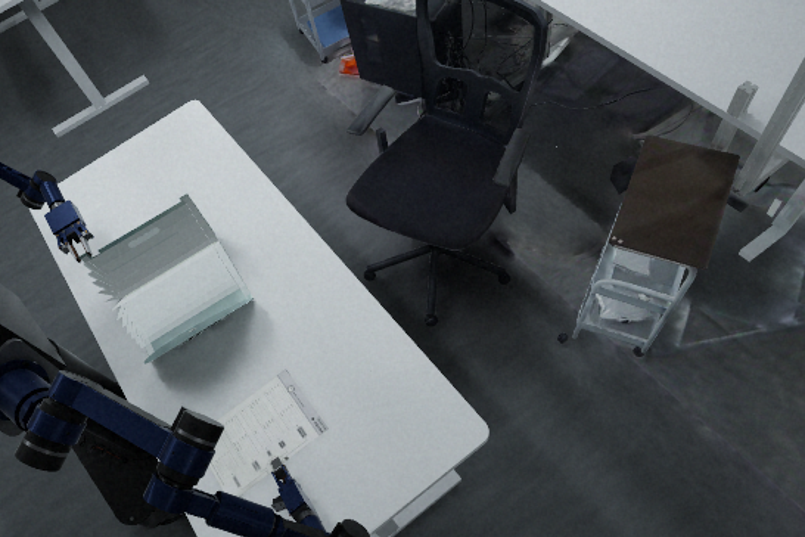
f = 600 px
The width of the light teal accordion folder is 1.1 feet.
The distance from the camera to the light teal accordion folder is 5.5 feet.
